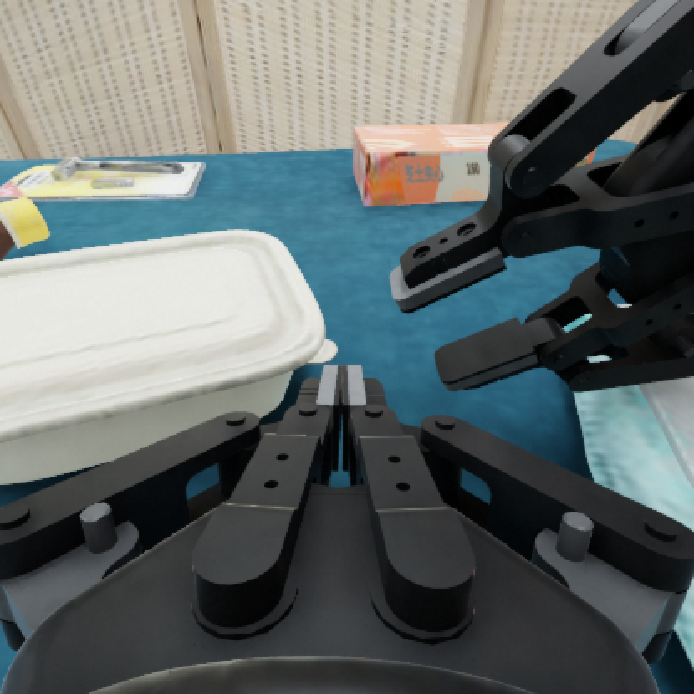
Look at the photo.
How far past the fingertips, in the pointing direction, is the spot at (380, 203)?

Approx. 307 millimeters

Given the gripper's current pointing direction, how far ahead of the fingertips is the razor package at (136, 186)?

Approx. 334 millimeters

What move in the plane normal to the approach direction makes the tool tip face the razor package head-on?

Left by 216 millimeters and up by 85 millimeters

how far sideways is the spot at (380, 203) from the tool tip

Right by 33 millimeters

What's the planar correction from the current tool axis to the spot at (12, 377)?

Left by 125 millimeters and up by 4 millimeters

Camera frame question: should the TCP go up or down to point at the spot at (380, 203)?

Up

How far in front of the end effector tip, along its axis, is the spot at (12, 377)?

Approx. 9 millimeters

